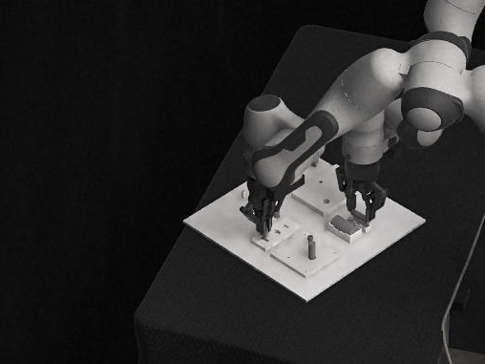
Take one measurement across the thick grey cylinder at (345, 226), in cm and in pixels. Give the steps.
Actual span ≈ 6.1 cm
Endpoints: (332, 218), (355, 232)
Span in the image = √((355 − 332)² + (232 − 218)²) = 27 px
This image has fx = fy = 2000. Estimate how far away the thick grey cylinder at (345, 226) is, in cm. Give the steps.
Distance = focal length × actual span / span in the image = 2000 × 6.1 / 27 = 451.9 cm
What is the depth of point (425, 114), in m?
3.828
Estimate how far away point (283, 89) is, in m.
4.883
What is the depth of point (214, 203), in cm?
452.6
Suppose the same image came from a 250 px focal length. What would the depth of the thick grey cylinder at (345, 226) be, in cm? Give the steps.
Distance = focal length × actual span / span in the image = 250 × 6.1 / 27 = 56.5 cm
